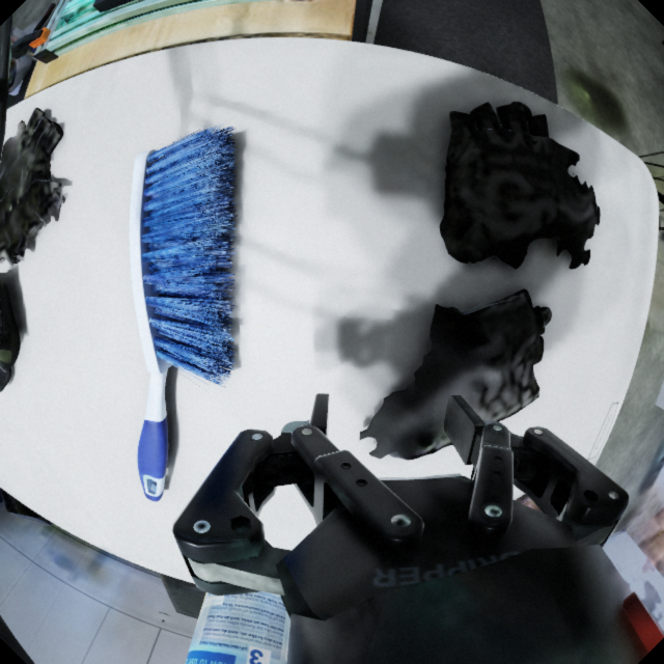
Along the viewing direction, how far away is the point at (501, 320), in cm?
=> 18.8 cm
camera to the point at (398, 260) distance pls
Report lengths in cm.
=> 20.2 cm
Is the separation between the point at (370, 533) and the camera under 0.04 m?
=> no
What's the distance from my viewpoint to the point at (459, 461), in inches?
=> 9.5 in
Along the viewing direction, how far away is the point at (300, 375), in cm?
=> 22.1 cm
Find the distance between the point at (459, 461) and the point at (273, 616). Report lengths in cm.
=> 23.1 cm
